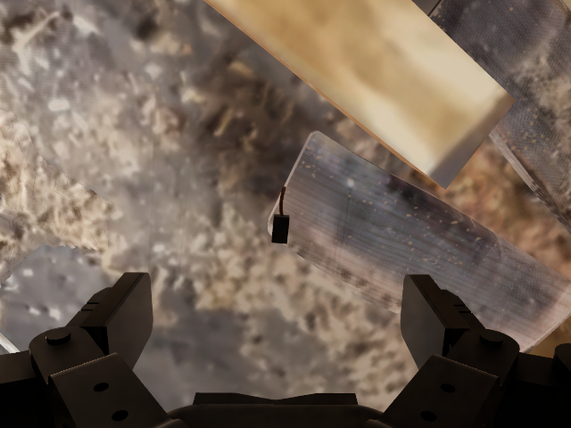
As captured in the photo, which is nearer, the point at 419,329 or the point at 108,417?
the point at 108,417

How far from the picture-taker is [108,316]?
0.377 feet

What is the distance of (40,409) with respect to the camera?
0.326 feet

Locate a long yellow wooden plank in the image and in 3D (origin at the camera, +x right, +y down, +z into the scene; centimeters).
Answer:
[433,85], at (5.2, -4.5, 16.0)

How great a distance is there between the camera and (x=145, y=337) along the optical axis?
0.143 meters

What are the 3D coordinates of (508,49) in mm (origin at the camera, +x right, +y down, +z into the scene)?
(107, -79, 218)

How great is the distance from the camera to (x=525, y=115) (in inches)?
8.86

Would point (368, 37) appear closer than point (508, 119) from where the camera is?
Yes

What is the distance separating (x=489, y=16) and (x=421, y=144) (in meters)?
0.096

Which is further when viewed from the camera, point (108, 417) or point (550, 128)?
point (550, 128)

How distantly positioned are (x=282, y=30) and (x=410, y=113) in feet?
0.175

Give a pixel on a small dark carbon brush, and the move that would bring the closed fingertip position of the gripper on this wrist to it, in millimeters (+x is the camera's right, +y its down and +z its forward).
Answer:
(282,236), offset (1, -16, 75)

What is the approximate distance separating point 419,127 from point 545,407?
9.8 cm

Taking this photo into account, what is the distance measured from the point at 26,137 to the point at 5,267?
7.5 centimetres

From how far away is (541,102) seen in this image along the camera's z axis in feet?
0.737

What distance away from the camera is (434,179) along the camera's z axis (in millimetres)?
169

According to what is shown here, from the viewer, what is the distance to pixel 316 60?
0.516 ft

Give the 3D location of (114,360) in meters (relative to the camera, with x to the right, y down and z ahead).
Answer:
(-0.032, 0.028, 0.086)

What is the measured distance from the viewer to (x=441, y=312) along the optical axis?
0.119m
